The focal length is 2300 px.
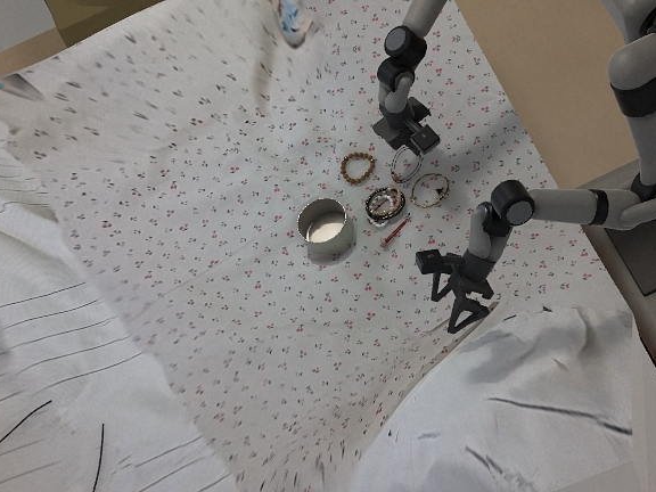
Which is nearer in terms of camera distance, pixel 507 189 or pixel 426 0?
pixel 507 189

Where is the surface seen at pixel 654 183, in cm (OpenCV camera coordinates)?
(57.1, -10.9, 402.5)

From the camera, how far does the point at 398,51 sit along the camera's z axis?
4.30 meters

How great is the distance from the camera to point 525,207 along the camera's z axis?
155.48 inches

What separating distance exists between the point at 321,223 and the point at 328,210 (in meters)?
0.03

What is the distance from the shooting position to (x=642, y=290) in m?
4.61

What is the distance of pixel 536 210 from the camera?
13.024 feet

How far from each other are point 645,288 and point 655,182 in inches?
24.41

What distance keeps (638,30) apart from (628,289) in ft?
2.61

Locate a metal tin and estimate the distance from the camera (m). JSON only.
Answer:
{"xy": [328, 232], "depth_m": 4.473}

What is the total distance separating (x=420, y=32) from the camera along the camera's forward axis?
4316 millimetres

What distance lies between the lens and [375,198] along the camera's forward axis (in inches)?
176.54

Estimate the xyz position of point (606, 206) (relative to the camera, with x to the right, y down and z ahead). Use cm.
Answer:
(48.5, -6.9, 401.2)

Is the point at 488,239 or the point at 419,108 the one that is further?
the point at 419,108

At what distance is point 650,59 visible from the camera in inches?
153.16

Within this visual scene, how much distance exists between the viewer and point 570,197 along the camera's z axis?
13.094 feet

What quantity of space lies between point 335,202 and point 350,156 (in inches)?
5.27
